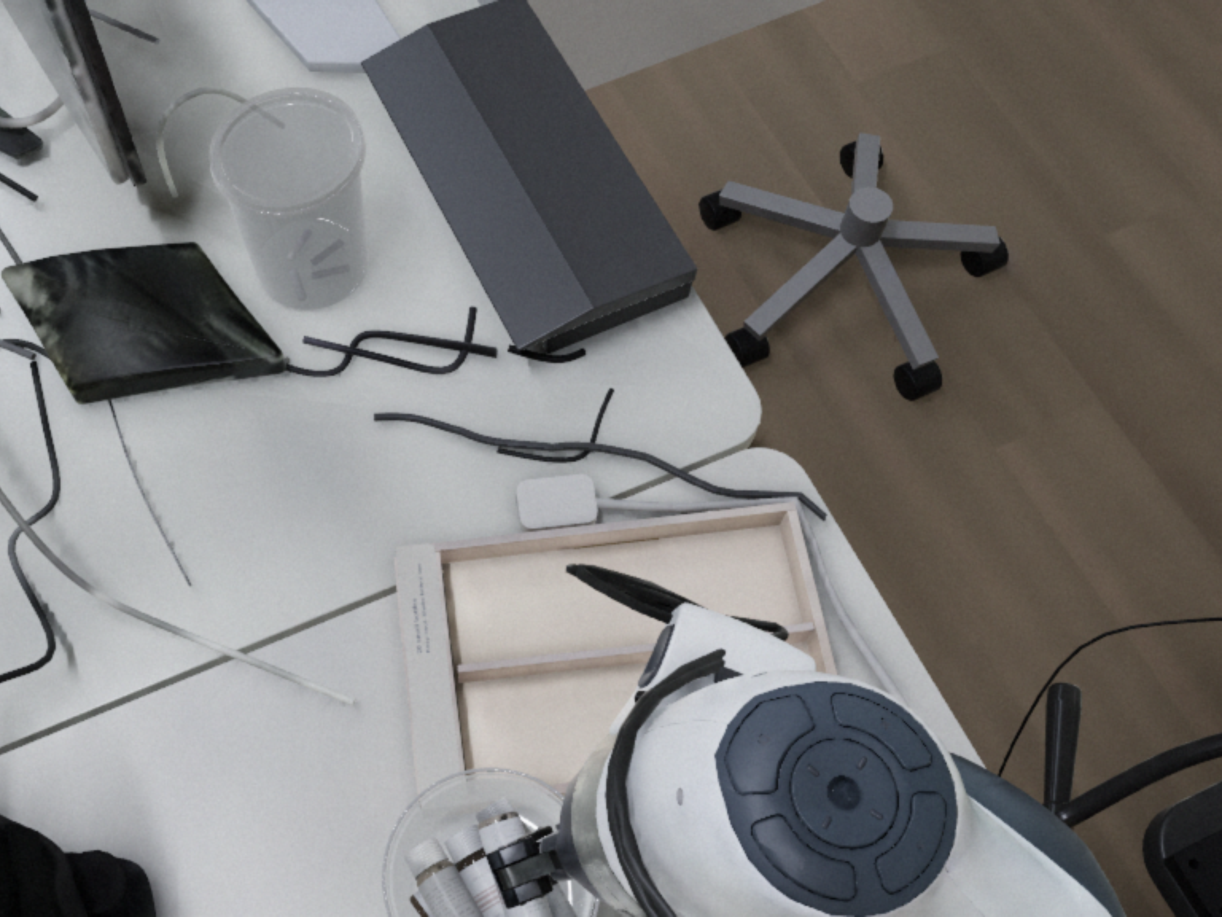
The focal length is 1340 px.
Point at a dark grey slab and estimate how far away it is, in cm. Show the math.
Location: (468, 134)
Edge pixels: (444, 215), (607, 126)
Apparent size = √((607 - 444)² + (215 - 126)²) = 186 px
True size ≈ 14.8 cm
Distance = focal length × true size / apparent size = 1340 × 14.8 / 186 = 106.6 cm
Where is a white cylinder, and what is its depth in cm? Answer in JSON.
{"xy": [451, 901], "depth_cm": 72.2}
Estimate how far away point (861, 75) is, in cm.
205.1
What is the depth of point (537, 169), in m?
1.033
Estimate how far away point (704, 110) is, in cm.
203.1
